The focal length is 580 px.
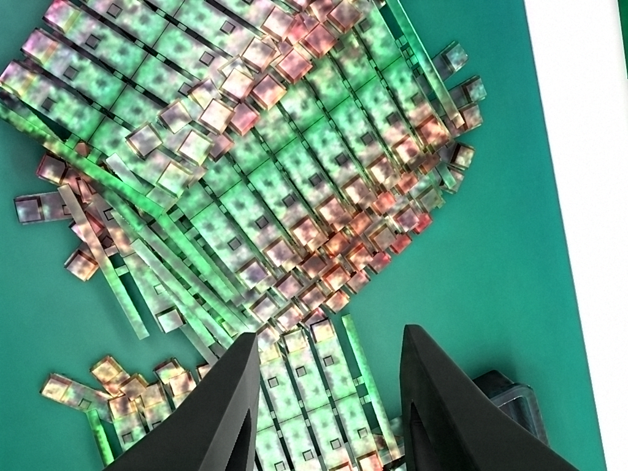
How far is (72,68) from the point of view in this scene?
17.8 centimetres

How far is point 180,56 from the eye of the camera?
0.595 ft

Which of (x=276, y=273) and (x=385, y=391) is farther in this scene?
(x=385, y=391)

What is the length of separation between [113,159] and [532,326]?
196 millimetres

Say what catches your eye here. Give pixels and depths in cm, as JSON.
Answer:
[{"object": "green circuit board panel", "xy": [59, 104], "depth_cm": 17.8}]

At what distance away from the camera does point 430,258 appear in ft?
0.80

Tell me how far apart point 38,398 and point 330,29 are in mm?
172

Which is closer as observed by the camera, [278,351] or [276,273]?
[276,273]

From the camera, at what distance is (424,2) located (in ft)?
0.71

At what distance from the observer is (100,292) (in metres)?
0.21

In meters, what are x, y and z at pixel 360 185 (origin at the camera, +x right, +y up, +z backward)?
(0.017, 0.018, -0.206)

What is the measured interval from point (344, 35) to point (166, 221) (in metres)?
0.09

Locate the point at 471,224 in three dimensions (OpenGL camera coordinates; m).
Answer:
(0.067, 0.005, -0.245)

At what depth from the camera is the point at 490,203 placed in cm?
24.5

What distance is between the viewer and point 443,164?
22.5 centimetres

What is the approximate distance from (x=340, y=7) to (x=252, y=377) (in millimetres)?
129

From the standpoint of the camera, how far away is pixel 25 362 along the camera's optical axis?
21.4cm

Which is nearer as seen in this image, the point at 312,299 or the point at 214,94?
the point at 214,94
